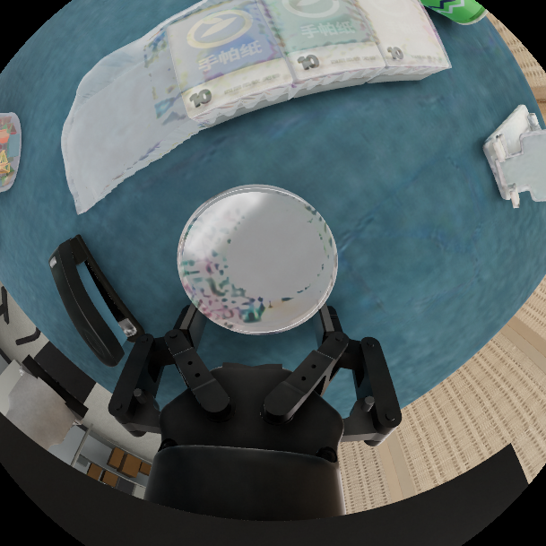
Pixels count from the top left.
**Question:** Estimate depth: the clear plastic pack at column 248, row 73. A rough figure will do.
**Answer:** ~8 cm

**Question:** I need to know: is the surface at column 359, row 482 nearer the camera than the black stapler at column 78, row 280 is? Answer yes or no.
**Answer:** No

**Question:** What's the spatial distance between the clear plastic pack at column 248, row 73 and the black stapler at column 78, row 280? A rough figure will do.
**Answer:** ~19 cm

**Question:** Depth reading at the surface at column 77, row 248? A rough figure will do.
**Answer:** ~15 cm

**Question:** I need to know if the surface at column 74, row 299 is closer than 8.8 cm to the camera. Answer yes or no.
**Answer:** No

**Question:** How distant is the surface at column 74, row 299 from the surface at column 204, row 322? A rough figure will do.
**Answer:** ~11 cm

**Question:** Compute the depth of the surface at column 204, row 322 in camera coordinates. A rough figure will do.
**Answer:** ~17 cm

**Question:** Relative to the camera, is the surface at column 335, row 84 farther off than the surface at column 85, row 277? Answer yes or no.
**Answer:** No

